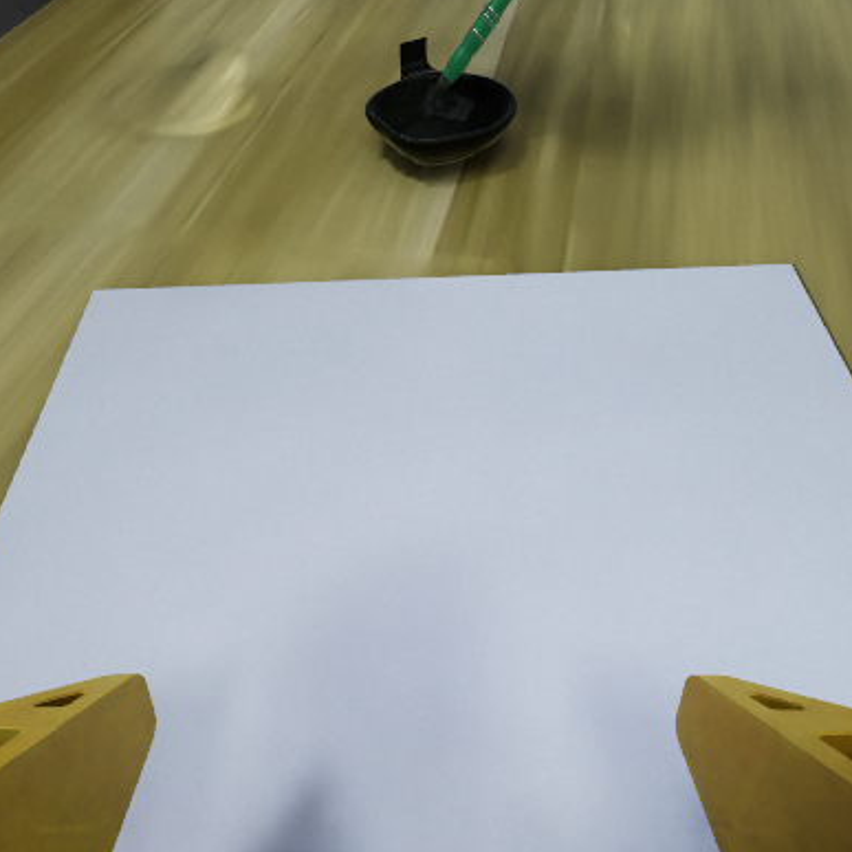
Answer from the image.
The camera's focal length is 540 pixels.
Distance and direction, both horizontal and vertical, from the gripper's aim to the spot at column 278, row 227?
Left 6.6 centimetres, up 8.0 centimetres.
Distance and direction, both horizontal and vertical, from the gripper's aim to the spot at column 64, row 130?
Left 20.9 centimetres, up 13.4 centimetres.
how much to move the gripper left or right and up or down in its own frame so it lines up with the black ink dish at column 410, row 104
Left 0.1 centimetres, up 14.2 centimetres.
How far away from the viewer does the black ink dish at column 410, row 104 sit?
29.6 centimetres.
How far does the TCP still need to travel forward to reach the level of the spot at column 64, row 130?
31.2 centimetres.
